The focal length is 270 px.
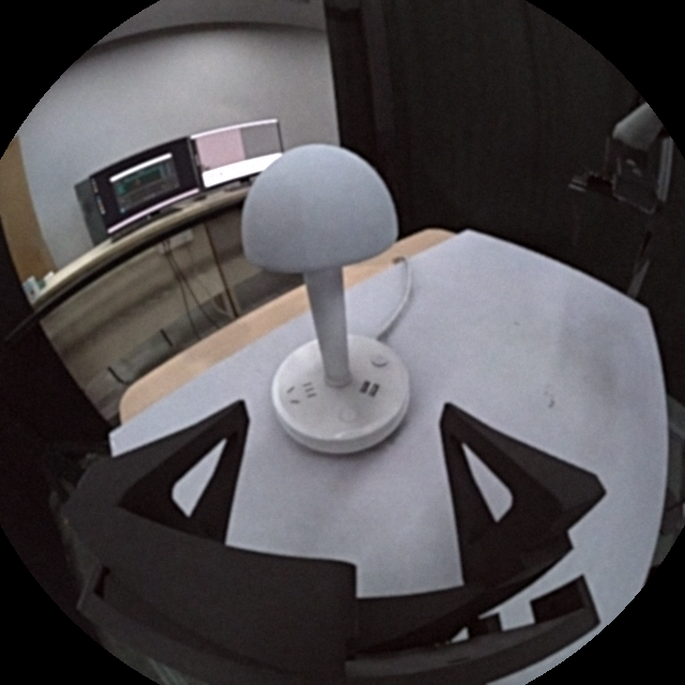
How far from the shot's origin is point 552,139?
702mm

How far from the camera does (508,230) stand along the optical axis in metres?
1.174

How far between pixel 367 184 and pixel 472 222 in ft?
4.746

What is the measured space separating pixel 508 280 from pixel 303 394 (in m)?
0.389

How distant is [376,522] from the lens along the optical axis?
15.7 centimetres

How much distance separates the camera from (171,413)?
24.1 centimetres

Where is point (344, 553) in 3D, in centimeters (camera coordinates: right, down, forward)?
(0.1, 14.2, 14.1)

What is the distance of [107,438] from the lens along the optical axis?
81.7 cm

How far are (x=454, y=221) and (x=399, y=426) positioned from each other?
4.915 feet

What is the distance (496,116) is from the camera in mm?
813

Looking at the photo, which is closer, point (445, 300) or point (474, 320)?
point (474, 320)

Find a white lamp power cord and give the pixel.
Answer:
(400, 309)

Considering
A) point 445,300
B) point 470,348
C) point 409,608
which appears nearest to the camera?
point 409,608

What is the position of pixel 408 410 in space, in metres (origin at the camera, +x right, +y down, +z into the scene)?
(0.058, 0.060, 0.227)

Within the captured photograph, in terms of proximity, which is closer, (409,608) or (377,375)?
(409,608)

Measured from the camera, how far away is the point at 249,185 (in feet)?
4.049

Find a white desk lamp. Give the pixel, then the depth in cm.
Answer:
(321, 206), 10.0 cm

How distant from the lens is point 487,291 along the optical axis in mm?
364

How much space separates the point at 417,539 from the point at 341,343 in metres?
0.151
